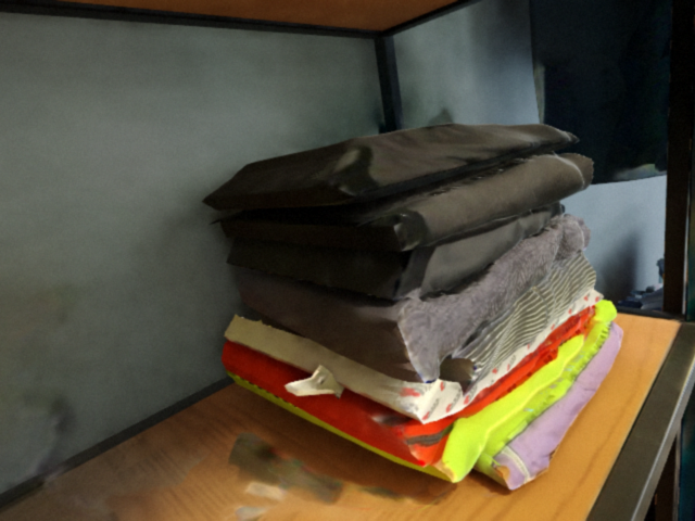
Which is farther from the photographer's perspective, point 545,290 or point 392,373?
point 545,290

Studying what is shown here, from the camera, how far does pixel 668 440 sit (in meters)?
0.271

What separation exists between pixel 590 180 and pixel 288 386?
302 millimetres

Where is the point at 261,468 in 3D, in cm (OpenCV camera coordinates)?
(-6.0, 14.3, 29.7)

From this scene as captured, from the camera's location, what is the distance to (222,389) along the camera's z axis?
0.411m

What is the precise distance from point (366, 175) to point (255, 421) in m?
0.230

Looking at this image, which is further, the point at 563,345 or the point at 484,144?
the point at 563,345

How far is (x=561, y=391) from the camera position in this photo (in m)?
0.300

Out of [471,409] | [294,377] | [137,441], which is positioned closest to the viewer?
[471,409]

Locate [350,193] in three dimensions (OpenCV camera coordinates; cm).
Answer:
(0.1, -3.5, 22.3)

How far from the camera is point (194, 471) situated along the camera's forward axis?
30.4cm

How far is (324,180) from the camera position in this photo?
0.231m

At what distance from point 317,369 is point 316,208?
0.109 m

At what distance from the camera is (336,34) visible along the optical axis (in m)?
0.492

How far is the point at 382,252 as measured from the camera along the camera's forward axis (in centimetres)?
23.6

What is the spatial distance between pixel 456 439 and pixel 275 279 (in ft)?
0.539

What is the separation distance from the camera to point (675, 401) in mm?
295
